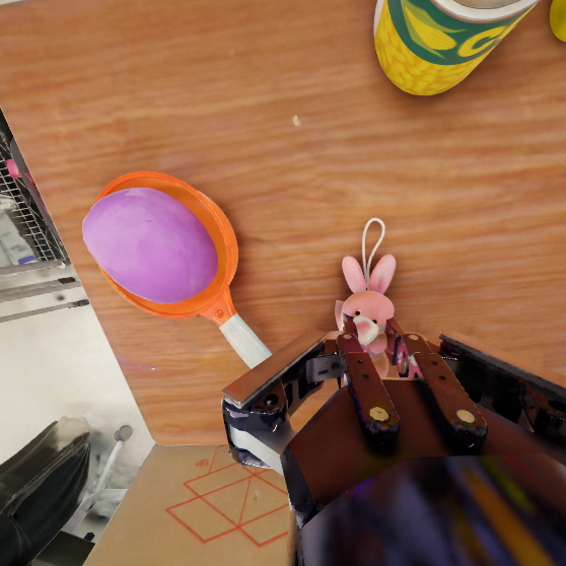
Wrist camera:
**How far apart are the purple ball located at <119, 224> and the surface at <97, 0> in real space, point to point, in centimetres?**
13.4

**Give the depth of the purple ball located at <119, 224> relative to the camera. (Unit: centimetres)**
12.9

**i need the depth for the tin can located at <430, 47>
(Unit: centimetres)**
10.3

